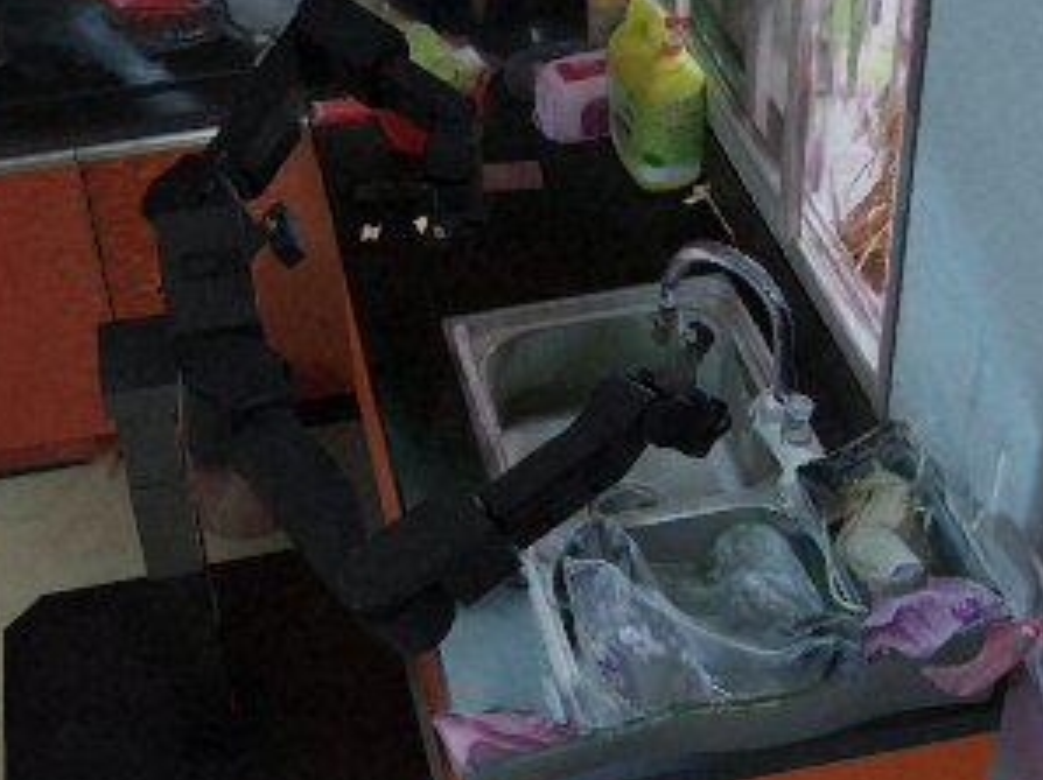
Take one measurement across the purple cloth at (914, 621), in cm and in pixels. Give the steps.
Physical span ≈ 14.8 cm
Opposite edges: (861, 639), (996, 594)
Apparent span = √((996 − 861)² + (639 − 594)²) = 142 px
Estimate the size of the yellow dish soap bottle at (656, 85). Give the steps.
Physical span ≈ 28.6 cm
Opposite edges: (656, 4), (656, 192)
Apparent span = 192 − 4 = 188 px
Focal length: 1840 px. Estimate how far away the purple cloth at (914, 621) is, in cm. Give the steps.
Depth = focal length × physical span ÷ apparent span = 1840 × 14.8 ÷ 142 = 191.8 cm
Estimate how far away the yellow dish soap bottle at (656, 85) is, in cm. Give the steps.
Depth = focal length × physical span ÷ apparent span = 1840 × 28.6 ÷ 188 = 279.9 cm
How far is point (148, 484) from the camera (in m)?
2.392
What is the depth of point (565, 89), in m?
2.943
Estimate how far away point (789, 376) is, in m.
2.245
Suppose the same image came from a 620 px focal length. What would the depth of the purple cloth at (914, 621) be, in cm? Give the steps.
Depth = focal length × physical span ÷ apparent span = 620 × 14.8 ÷ 142 = 64.6 cm
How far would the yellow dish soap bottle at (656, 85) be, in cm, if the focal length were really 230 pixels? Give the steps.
Depth = focal length × physical span ÷ apparent span = 230 × 28.6 ÷ 188 = 35.0 cm
